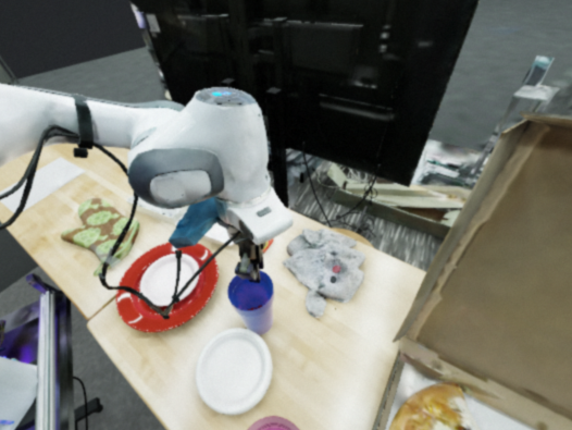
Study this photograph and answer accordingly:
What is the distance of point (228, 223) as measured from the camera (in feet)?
1.321

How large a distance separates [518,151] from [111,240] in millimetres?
920

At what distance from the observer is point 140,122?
35.9 centimetres

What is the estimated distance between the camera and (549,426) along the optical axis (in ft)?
1.588

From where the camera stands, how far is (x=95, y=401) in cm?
122.9

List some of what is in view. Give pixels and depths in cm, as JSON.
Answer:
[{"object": "grey animal hand puppet", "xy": [326, 258], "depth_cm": 69.0}, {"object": "blue cup", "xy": [261, 319], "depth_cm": 53.4}, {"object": "white paper plates", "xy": [224, 377], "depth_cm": 53.6}]

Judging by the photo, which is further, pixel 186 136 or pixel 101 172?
pixel 101 172

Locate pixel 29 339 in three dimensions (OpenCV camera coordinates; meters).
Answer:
(-0.744, 0.358, 0.731)

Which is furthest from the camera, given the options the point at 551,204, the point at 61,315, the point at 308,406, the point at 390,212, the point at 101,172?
the point at 390,212

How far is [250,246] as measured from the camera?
44.5 centimetres

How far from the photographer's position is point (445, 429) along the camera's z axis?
47.3cm

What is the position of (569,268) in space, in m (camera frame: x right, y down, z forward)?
(0.368, 0.070, 0.391)

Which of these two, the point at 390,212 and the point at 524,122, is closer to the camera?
the point at 524,122

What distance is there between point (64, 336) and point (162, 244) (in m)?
0.398

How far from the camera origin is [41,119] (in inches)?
12.19

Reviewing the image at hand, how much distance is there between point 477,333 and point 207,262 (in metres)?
0.476

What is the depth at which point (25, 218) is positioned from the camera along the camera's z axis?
2.919 ft

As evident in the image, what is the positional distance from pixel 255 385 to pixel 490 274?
1.478 ft
